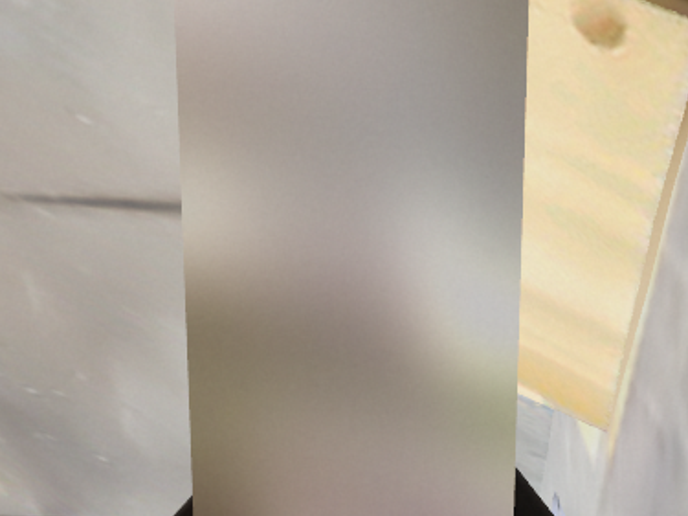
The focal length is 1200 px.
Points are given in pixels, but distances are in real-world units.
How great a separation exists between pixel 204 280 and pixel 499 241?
1.9 cm

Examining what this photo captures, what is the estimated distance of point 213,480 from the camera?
7.8 centimetres

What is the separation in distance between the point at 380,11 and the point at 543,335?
876 millimetres

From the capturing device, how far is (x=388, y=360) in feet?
0.250

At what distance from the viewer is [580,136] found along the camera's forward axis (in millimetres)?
747

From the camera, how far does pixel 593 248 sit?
2.675ft

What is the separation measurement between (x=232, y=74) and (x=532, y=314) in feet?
2.830

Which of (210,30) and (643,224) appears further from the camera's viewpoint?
(643,224)

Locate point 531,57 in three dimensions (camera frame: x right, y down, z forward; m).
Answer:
(0.114, -0.122, 0.733)

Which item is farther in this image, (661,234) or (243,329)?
(661,234)

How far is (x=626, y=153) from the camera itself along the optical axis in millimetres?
730

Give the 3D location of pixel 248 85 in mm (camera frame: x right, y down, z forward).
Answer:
(-6, -10, 73)

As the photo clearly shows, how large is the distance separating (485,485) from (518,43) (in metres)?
0.028

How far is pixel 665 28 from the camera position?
64.6cm

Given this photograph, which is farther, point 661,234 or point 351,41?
point 661,234

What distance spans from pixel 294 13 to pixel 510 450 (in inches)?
1.21

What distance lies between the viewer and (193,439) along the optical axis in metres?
0.078

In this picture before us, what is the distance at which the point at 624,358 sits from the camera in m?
0.891

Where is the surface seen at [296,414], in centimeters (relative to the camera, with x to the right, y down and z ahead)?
(-0.3, 1.0, 7.7)

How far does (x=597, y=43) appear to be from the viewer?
0.688 metres
